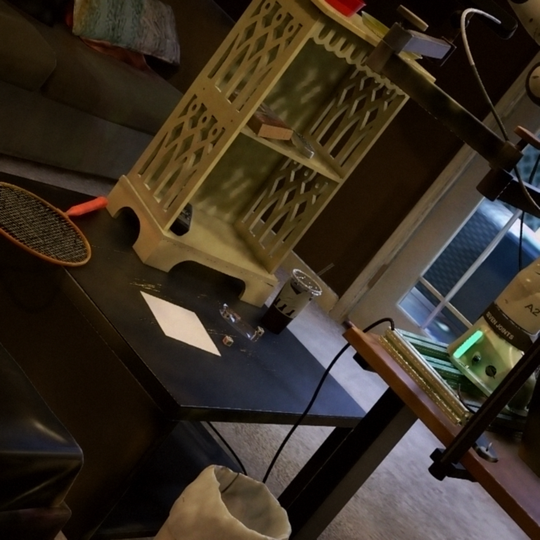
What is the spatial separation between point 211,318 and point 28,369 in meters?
0.49

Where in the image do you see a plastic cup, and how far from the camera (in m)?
(299,295), 3.236 m

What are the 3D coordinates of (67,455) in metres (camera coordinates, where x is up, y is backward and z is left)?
(-0.312, -2.177, 0.339)

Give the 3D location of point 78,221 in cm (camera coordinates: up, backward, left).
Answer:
(11.5, -305.5, 45.1)

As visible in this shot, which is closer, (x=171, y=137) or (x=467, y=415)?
(x=467, y=415)

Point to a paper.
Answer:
[181,327]

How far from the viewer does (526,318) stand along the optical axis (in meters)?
2.64

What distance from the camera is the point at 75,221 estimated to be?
304.3 cm

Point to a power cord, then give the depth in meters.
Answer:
(338,355), 2.650 meters

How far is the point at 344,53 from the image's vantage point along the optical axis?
9.964ft

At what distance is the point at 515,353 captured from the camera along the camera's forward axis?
104.22 inches

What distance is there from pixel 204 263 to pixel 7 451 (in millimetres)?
1207

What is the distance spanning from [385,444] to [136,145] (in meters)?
2.13

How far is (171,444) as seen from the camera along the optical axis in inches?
128.85

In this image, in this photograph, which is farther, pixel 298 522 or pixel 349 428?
pixel 349 428

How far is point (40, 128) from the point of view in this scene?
426.6cm

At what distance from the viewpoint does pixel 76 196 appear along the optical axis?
3188 millimetres

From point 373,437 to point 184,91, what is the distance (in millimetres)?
2398

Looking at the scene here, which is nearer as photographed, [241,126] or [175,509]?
[175,509]

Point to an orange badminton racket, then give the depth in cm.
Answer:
(85, 207), 307.4 cm

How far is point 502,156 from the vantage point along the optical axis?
1.76 m
